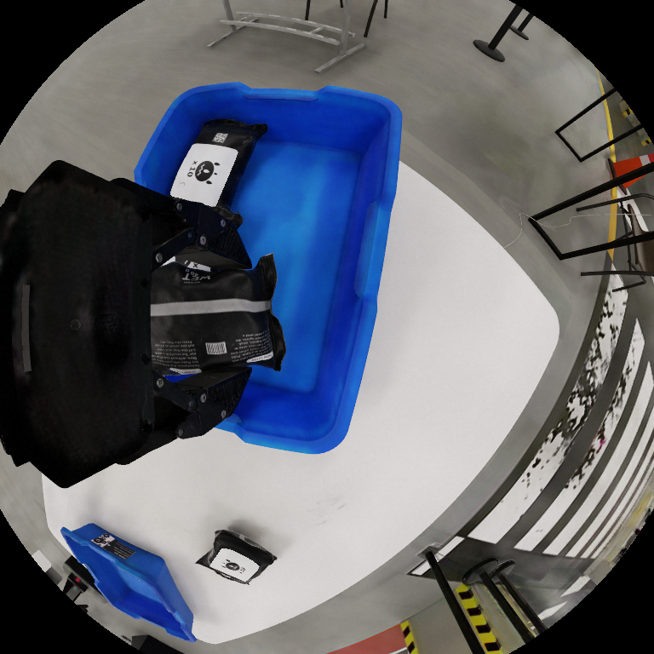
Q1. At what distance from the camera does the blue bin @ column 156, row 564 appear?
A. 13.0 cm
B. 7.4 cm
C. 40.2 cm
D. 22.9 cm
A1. D. 22.9 cm

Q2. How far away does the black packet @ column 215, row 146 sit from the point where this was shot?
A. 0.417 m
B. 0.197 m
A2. B. 0.197 m

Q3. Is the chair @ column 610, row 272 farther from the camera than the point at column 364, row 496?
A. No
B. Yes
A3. B. Yes

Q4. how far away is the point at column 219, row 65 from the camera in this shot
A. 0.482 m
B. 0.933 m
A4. B. 0.933 m

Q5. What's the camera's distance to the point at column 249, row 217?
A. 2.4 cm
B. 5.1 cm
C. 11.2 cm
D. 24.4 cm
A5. D. 24.4 cm

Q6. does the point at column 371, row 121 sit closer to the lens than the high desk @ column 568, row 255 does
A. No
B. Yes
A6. B. Yes

